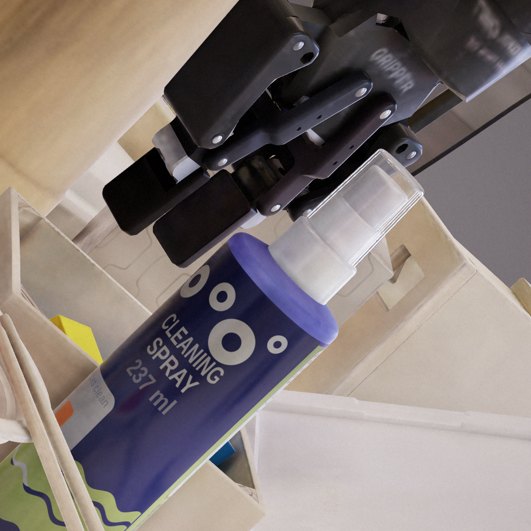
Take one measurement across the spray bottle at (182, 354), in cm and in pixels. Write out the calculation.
Physical span ≈ 4.9 cm
Endpoints: (147, 318), (247, 422)
Span in the image = sqrt((247 - 147)^2 + (422 - 318)^2) = 144 px
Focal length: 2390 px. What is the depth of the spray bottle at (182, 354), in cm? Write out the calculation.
Distance = focal length * physical span / span in the image = 2390 * 4.9 / 144 = 81.3 cm
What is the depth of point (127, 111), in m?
1.071
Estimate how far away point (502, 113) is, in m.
2.386
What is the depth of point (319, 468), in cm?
113.6
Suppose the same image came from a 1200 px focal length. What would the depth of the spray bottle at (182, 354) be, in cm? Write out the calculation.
Distance = focal length * physical span / span in the image = 1200 * 4.9 / 144 = 40.8 cm
